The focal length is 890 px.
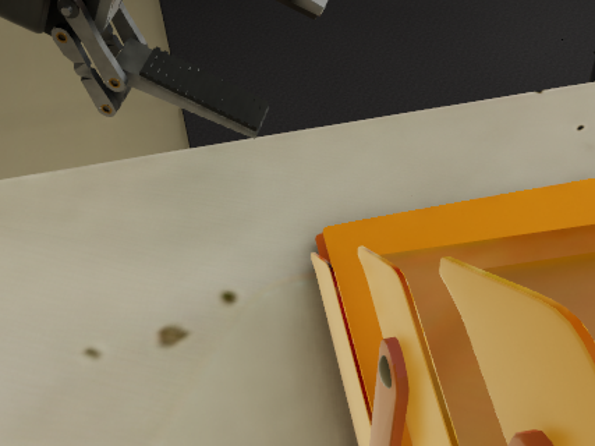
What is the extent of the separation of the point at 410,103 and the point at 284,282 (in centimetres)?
124.4

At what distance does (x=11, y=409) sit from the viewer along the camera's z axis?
0.381m

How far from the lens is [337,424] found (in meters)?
0.373

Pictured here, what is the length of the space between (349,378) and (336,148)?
0.173 m

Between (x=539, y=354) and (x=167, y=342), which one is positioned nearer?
(x=539, y=354)

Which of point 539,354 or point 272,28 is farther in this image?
point 272,28

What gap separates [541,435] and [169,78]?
0.326 metres

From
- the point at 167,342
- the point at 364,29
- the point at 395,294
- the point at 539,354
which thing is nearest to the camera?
the point at 539,354

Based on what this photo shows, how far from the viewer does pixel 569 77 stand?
5.471 ft

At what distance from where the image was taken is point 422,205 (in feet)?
1.502

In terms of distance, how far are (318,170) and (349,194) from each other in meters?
0.024

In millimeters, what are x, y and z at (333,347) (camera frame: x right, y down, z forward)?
(16, 56, 399)

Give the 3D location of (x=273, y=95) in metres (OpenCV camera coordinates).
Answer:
(-0.044, -0.237, 1.652)

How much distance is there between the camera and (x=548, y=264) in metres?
0.190

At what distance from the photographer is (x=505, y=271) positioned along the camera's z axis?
0.189 meters

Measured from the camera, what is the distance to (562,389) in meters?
0.123

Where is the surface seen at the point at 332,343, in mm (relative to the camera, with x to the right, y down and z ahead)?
(16, 54, 401)

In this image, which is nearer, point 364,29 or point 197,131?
point 197,131

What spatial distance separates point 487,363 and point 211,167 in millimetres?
334

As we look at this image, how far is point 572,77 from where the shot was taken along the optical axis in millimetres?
1667

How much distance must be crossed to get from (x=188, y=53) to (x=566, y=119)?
132.7 centimetres

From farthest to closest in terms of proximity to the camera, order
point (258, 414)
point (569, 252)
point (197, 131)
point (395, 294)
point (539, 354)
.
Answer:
point (197, 131) → point (258, 414) → point (569, 252) → point (395, 294) → point (539, 354)

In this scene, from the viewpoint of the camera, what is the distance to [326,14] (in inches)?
71.87
